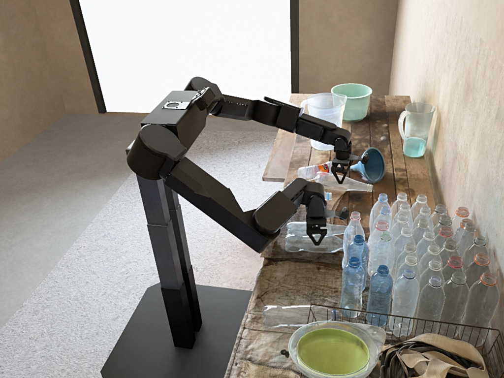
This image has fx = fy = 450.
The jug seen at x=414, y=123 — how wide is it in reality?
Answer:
14.6cm
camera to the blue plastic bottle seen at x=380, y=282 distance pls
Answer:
121.5cm
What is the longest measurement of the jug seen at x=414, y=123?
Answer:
24.7cm
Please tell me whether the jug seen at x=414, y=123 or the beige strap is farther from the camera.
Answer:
The jug
